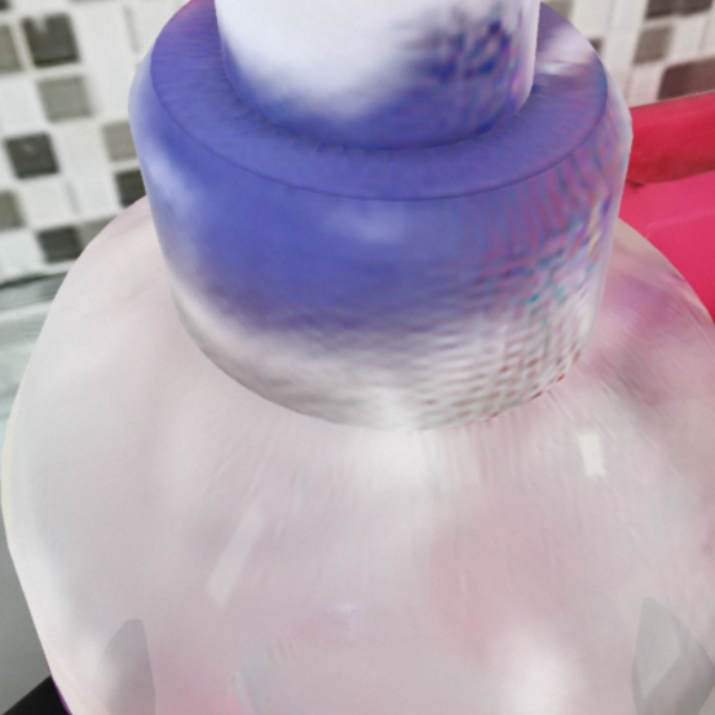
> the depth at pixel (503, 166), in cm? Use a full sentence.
The camera sees pixel (503, 166) at a depth of 4.3 cm.
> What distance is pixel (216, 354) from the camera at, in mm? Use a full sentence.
The distance between the lens and pixel (216, 354) is 53 mm.
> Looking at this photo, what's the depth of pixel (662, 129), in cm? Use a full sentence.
The distance between the lens and pixel (662, 129) is 33.3 cm.
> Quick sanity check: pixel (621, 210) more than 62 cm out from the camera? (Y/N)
N.
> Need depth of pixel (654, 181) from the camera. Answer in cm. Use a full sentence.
Pixel (654, 181) sits 35.0 cm from the camera.
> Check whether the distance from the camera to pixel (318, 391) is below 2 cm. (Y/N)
N.
